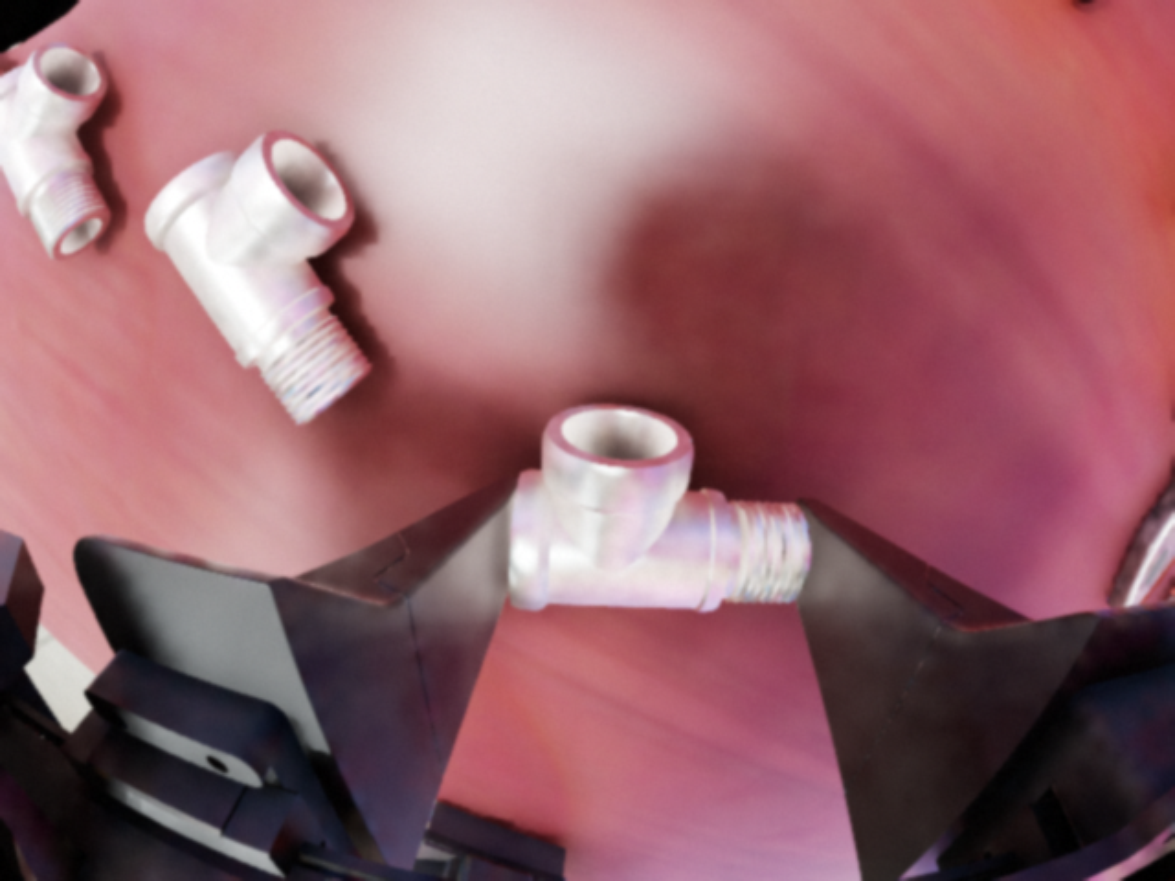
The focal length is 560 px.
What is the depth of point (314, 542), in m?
0.134
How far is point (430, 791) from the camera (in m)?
0.069
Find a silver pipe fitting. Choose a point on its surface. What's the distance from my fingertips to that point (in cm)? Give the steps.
Where the fingertips would meet: at (649, 513), depth ~ 11.1 cm
Silver pipe fitting: at (630, 533), depth ~ 8.9 cm
Ahead = object depth - fingertip depth = 8.9 - 11.1 = -2.2 cm
Right of the fingertips ~ -0.5 cm
Down from the fingertips ~ 0.0 cm
Distance = sqrt(ahead**2 + right**2 + down**2) = sqrt((-2.2)**2 + (-0.5)**2 + 0.0**2) = 2.3 cm
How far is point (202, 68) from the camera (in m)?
0.086
